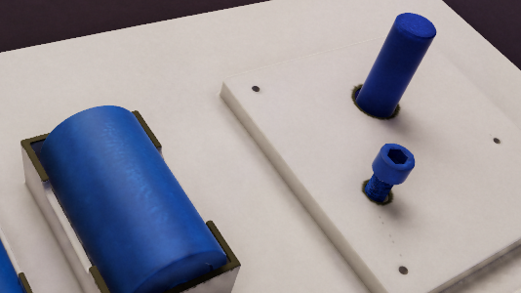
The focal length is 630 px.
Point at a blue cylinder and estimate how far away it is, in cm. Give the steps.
Location: (379, 99)
Opposite edges: (371, 115), (421, 15)
Size in the image = √((421 - 371)² + (115 - 15)²) = 112 px
Physical size ≈ 4.3 cm
Distance = focal length · physical size / size in the image = 630 · 4.3 / 112 = 24.2 cm
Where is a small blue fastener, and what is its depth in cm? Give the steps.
Location: (390, 165)
Opposite edges: (370, 198), (404, 147)
Size in the image = √((404 - 370)² + (198 - 147)²) = 61 px
Physical size ≈ 2.2 cm
Distance = focal length · physical size / size in the image = 630 · 2.2 / 61 = 22.7 cm
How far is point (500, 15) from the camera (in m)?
0.362
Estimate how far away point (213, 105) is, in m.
0.248
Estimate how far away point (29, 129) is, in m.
0.219
